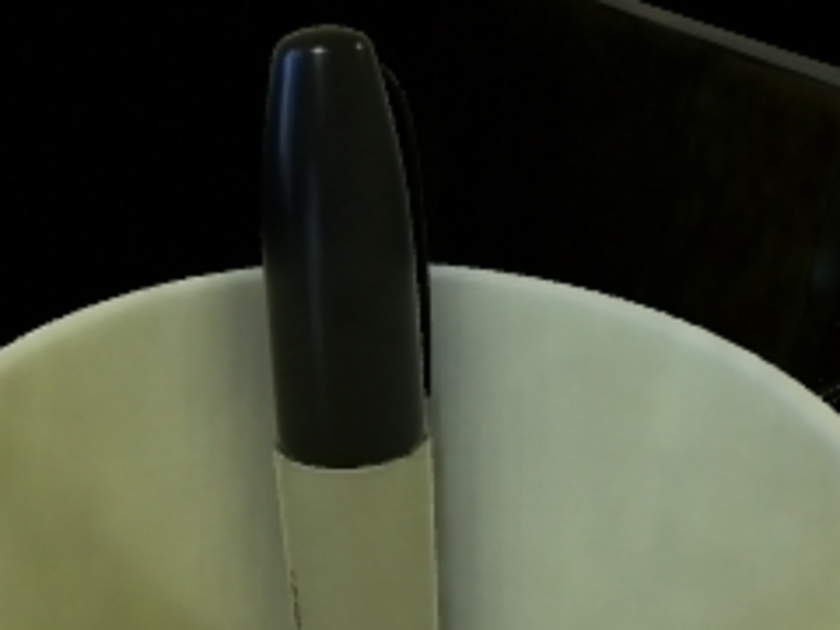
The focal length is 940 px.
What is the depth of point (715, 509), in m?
0.105
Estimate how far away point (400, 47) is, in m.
0.321
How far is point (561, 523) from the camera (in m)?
0.126
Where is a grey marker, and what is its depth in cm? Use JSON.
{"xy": [383, 568], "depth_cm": 11.7}
